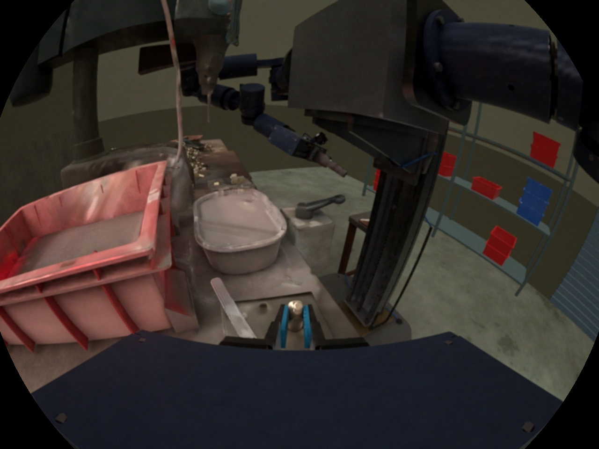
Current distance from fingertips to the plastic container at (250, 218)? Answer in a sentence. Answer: It measures 20.5 cm.
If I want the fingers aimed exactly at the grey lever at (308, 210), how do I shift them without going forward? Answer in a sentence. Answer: Shift 1.9 cm right and 10.8 cm up.
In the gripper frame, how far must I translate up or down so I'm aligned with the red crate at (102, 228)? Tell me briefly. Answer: 7.2 cm up relative to the gripper axis.
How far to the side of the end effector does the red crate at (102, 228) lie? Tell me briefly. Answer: Close to 36.5 cm left.
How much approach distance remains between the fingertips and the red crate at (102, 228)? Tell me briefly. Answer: 11.0 cm ahead.
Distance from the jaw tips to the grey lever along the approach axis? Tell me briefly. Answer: 20.9 cm in the pointing direction.
